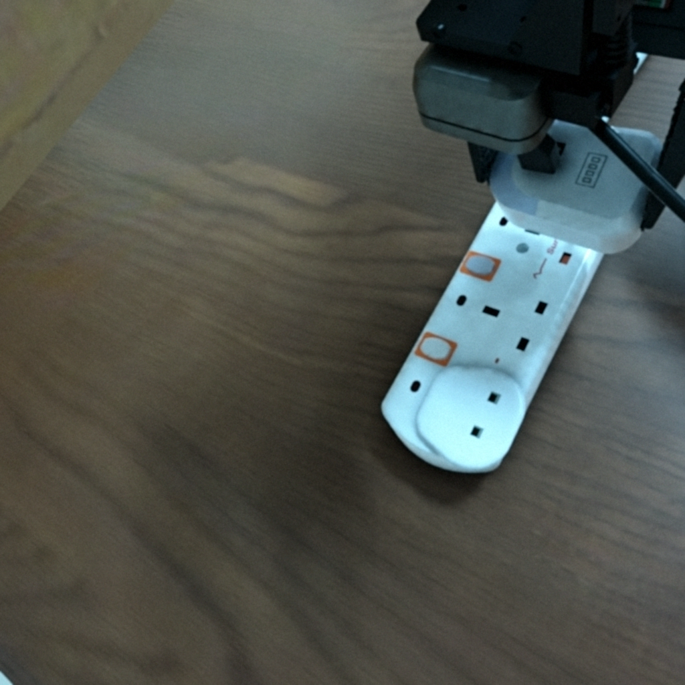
**Between the white rounded block near column 483, row 432 and the point at column 208, row 185, which is further from where the shot was taken? Return JSON.**
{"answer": "point at column 208, row 185"}

**Could you estimate how much farther the point at column 168, row 154 is from the camera than the black charging cable near column 641, row 170? (in inches) Return JSON.**
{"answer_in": 12.5}

**Compare the point at column 419, row 74 with the point at column 247, row 632: which one is closer to the camera? Return JSON.**
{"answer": "point at column 419, row 74"}

